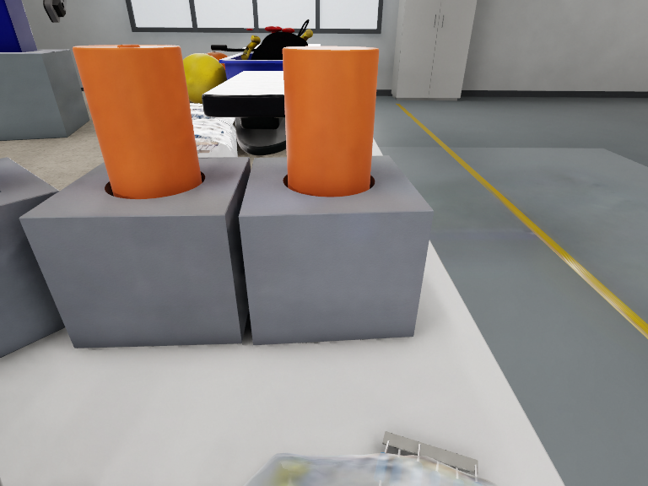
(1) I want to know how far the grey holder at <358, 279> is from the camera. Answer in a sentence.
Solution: The grey holder at <358, 279> appears at a camera distance of 0.189 meters.
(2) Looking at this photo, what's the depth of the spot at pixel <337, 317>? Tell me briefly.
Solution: The depth of the spot at pixel <337, 317> is 0.200 meters.
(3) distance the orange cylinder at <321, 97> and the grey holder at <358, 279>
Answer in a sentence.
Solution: The estimated distance from the grey holder at <358, 279> to the orange cylinder at <321, 97> is 0.087 meters.
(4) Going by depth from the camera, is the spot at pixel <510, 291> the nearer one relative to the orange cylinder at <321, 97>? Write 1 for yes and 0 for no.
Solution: 0
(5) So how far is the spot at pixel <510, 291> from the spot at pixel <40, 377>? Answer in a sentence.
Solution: distance from the spot at pixel <510, 291> to the spot at pixel <40, 377> is roughly 1.500 meters
